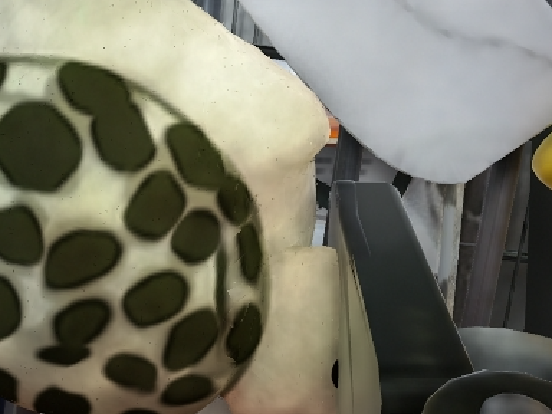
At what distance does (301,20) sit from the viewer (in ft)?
0.30

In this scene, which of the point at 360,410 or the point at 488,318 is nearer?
the point at 360,410

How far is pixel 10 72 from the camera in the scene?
0.07m

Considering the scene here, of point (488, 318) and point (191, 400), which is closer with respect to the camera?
point (191, 400)

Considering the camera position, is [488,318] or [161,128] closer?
[161,128]

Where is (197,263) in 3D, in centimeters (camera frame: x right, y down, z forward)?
(-0.8, 0.6, 7.6)

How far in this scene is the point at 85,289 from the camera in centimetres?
7.5

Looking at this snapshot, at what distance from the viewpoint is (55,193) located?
2.88 inches

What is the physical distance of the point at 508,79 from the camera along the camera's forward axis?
0.09 m

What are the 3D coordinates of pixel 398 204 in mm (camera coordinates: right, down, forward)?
(13, 0, 81)

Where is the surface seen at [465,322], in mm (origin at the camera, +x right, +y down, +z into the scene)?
(25, 15, 104)

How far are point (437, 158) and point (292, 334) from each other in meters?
0.03

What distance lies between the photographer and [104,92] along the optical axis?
7.3 centimetres

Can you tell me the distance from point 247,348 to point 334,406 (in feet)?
0.04

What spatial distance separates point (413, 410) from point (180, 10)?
44 mm

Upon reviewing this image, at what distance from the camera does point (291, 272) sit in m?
0.08

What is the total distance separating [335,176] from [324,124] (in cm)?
2.2

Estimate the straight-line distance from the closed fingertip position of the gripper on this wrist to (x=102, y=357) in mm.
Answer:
20

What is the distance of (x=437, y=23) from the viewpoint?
0.09 meters

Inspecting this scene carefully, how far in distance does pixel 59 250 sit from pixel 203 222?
0.046ft

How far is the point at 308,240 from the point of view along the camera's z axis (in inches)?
3.40

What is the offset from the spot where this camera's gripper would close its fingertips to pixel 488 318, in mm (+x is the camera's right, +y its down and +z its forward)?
(46, 10, 9)

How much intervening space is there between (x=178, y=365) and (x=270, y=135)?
25 mm
